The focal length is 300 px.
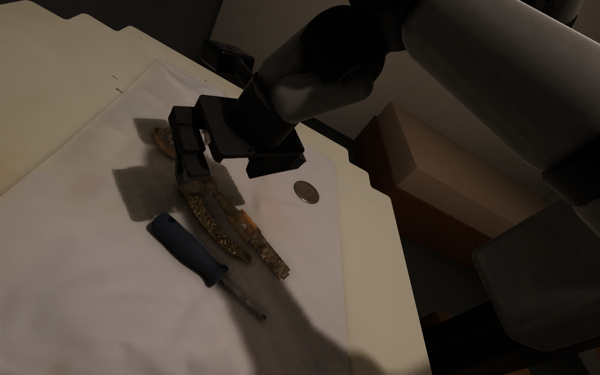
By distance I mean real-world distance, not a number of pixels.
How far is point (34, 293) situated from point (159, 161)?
0.20 m

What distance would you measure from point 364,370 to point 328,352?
55 mm

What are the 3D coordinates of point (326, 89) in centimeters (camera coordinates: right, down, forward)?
(2.0, -7.6, 23.2)

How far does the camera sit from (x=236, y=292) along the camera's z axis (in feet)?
1.06

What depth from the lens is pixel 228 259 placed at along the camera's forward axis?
0.36m

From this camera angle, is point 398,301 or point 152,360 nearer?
point 152,360

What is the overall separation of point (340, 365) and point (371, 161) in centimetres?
193.2

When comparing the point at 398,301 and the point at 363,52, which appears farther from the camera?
the point at 398,301

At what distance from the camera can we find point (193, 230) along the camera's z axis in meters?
0.36

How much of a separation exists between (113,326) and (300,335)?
189mm

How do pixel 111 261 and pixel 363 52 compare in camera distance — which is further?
pixel 111 261

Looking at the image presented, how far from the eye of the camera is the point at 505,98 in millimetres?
155

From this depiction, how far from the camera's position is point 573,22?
562 millimetres

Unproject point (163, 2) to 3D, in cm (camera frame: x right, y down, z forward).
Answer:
(-50.5, -68.7, 110.6)

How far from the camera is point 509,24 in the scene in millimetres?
152

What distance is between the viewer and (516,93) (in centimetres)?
15.1

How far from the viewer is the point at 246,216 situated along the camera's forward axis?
414mm
